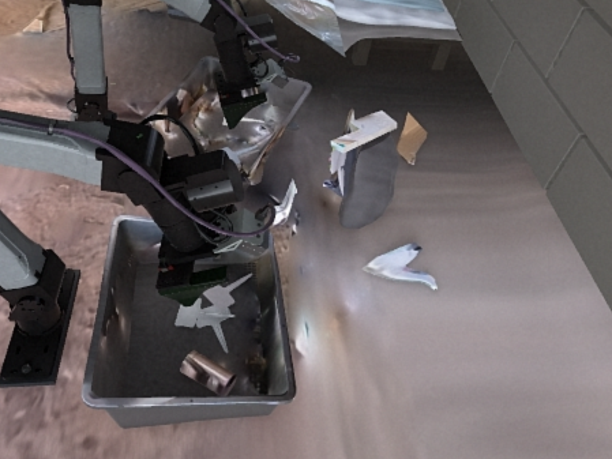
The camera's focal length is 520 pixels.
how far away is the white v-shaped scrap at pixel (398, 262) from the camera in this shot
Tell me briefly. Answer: Depth: 109.5 centimeters.
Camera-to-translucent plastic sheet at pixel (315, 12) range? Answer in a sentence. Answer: The depth is 139.1 centimeters.
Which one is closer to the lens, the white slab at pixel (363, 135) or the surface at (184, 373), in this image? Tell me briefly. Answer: The surface at (184, 373), it seems.
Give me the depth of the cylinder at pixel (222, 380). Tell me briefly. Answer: Somewhere near 83.8 centimeters.
